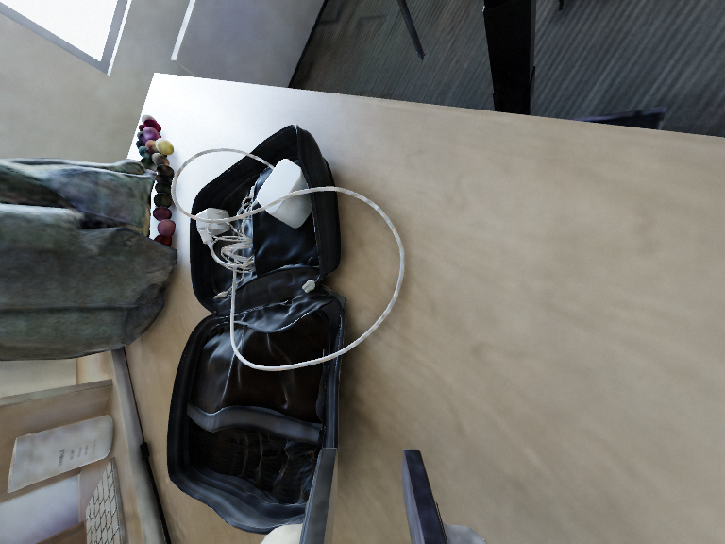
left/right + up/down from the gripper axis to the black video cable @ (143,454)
32.2 centimetres to the left and 19.5 centimetres down

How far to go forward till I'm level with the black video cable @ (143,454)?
~23.2 centimetres

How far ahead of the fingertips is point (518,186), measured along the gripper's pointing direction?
~4.1 centimetres

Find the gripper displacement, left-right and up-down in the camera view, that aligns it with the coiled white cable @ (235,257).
13.4 centimetres to the left and 9.2 centimetres up

